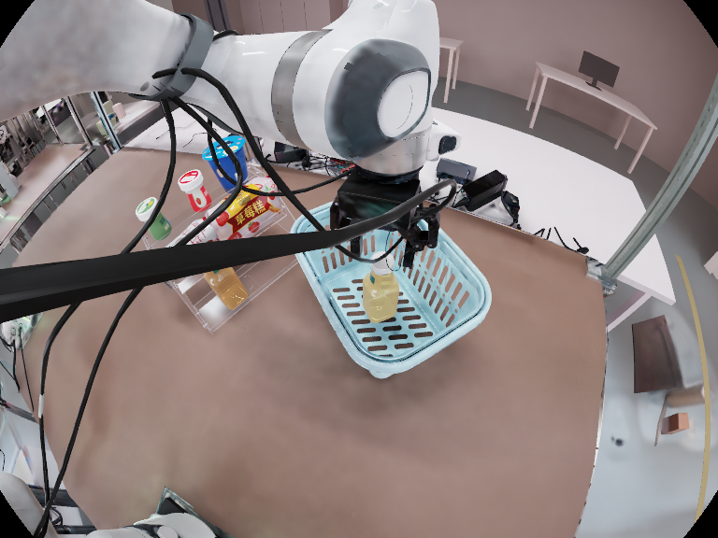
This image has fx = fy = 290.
What distance is the blue basket seen at x=325, y=292 from the camera at? -> 43.2 cm
Is the red bottle seen at x=197, y=188 out past 30 cm from the camera? -> Yes
In the actual world, the red bottle seen at x=197, y=188 is how far from the juice bottle seen at x=376, y=292? -> 42.6 cm
Please report the distance between the lens and the big adapter seen at x=482, y=183. -> 81.3 cm
Please identify which of pixel x=149, y=458 and pixel x=386, y=162 is nearest the camera. -> Pixel x=386, y=162
Depth to the juice bottle seen at x=376, y=292, please. -> 49.9 cm
Depth reading at pixel x=362, y=431? -> 45.3 cm
